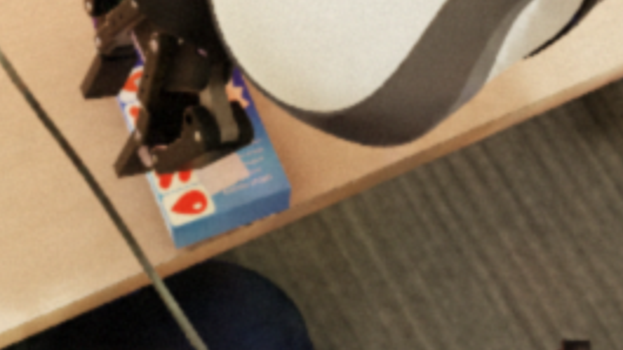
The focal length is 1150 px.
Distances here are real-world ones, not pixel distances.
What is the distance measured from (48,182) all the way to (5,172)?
0.082 ft

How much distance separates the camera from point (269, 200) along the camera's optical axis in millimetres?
672

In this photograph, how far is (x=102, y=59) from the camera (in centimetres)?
60.2

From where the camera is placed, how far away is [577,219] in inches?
63.50

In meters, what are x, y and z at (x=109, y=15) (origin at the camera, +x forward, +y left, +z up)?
(0.573, 0.100, 0.078)

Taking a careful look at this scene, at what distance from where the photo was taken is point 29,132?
2.253 ft

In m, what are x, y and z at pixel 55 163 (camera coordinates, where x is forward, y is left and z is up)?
(0.681, 0.152, 0.007)

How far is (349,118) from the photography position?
335 mm

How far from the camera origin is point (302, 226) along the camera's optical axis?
4.996ft

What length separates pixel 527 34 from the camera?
34.6 centimetres

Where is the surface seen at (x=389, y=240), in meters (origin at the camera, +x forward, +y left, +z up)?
(1.540, -0.103, -0.088)

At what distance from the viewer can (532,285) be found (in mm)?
1555

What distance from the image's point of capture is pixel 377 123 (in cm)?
33.5
